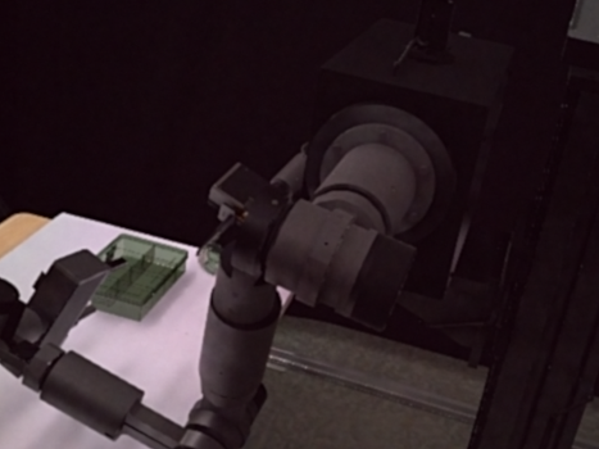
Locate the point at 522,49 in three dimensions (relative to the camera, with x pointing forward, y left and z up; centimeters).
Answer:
(207.5, -54.2, 42.5)

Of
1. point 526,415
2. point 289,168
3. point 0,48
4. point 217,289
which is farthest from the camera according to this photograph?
point 0,48

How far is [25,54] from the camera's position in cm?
256.4

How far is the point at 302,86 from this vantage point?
2.301 meters

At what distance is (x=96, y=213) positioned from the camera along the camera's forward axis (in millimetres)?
2626

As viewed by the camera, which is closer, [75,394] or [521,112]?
[75,394]

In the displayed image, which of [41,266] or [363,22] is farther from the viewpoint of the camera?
[363,22]

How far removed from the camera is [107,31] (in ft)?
7.870

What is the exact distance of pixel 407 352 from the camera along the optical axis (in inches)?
101.51

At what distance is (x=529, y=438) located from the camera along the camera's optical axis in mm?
1112

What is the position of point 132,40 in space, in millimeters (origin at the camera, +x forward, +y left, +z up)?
(2387, 455, 503)

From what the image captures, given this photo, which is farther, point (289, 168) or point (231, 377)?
point (289, 168)

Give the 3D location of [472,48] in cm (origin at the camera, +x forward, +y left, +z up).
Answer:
(106.3, -21.5, 21.9)

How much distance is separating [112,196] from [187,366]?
4.329 feet

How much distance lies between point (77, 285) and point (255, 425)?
1.232 meters

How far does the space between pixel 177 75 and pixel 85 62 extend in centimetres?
30.9

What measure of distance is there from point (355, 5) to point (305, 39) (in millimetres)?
168

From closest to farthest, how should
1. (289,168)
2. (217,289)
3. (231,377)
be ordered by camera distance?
(217,289) → (231,377) → (289,168)

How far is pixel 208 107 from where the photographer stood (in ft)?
7.747

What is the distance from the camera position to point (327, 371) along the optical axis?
2405 mm

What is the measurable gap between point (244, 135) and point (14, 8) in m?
0.781

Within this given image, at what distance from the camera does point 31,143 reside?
2686 mm

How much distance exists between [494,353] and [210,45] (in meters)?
1.503
